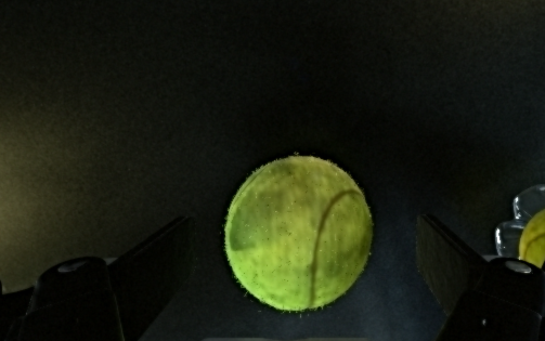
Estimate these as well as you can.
(1) How far does the point at (405, 224) sit from the green ball at (319, 247), in centimetres?
Solution: My estimate is 8.9 centimeters.
(2) Estimate how far the point at (306, 191) lies from the point at (239, 323) in the physical scene. Give it in centimetres.
Solution: Somewhere around 14.2 centimeters.
(3) distance camera the point at (370, 172)
Give it in centimetres.
Solution: Estimated at 15.7 centimeters.
(4) Is the separation between the green ball at (319, 247) and the camera under 5 centimeters? Answer yes or no.
Solution: No.
(5) the depth at the point at (482, 31), in centimetres?
Solution: The depth is 11.9 centimeters.
(6) Say the depth of the point at (306, 191). Give it in centimetres.
Solution: I'd say 11.0 centimeters.
(7) is the point at (239, 323) more distant from the lens than the point at (410, 260)
Answer yes or no.
Solution: Yes.
